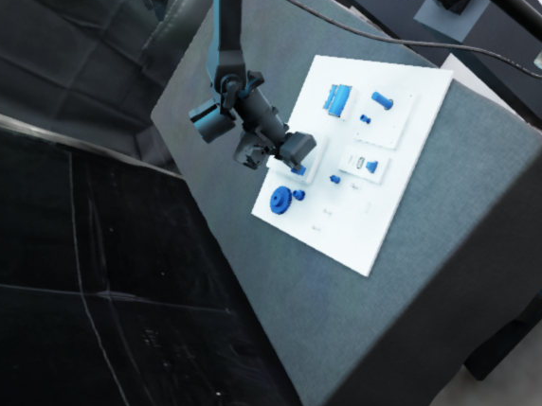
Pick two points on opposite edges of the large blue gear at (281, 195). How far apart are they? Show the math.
Physical size: about 6.2 cm
Edge pixels: (276, 213), (285, 186)
Size in the image = sqrt((285 - 276)^2 + (213 - 186)^2) = 28 px
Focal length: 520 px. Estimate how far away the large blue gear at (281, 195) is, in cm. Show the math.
Depth = focal length * physical size / size in the image = 520 * 6.2 / 28 = 115.1 cm
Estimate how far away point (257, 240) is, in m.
1.156
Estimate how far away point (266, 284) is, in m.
1.097
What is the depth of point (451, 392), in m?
1.550
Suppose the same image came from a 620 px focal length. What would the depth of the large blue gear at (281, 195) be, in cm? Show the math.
Depth = focal length * physical size / size in the image = 620 * 6.2 / 28 = 137.3 cm
